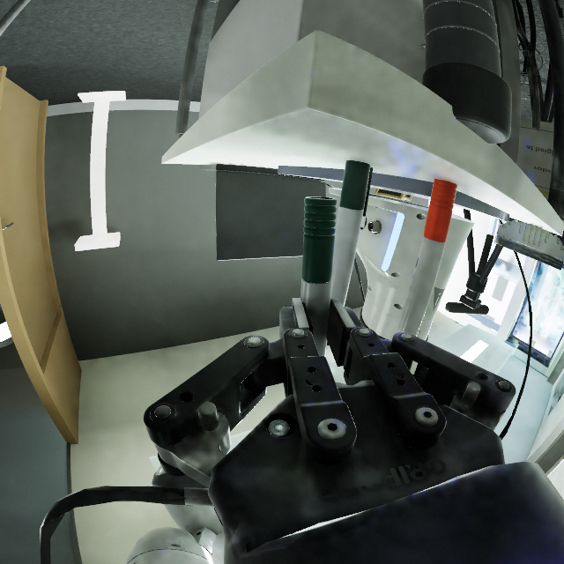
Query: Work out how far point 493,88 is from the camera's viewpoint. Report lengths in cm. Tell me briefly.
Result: Its depth is about 6.6 cm.
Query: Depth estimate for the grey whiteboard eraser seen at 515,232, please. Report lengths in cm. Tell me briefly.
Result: The grey whiteboard eraser seen at 515,232 sits about 34.2 cm away.
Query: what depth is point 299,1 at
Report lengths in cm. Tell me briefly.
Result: Looks like 15.2 cm.
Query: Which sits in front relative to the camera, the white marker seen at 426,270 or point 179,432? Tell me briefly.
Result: Point 179,432 is nearer the lens.
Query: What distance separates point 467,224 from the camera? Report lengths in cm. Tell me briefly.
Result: 27.0 cm or so.
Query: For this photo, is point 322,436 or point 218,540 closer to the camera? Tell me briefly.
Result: The closer one is point 322,436.
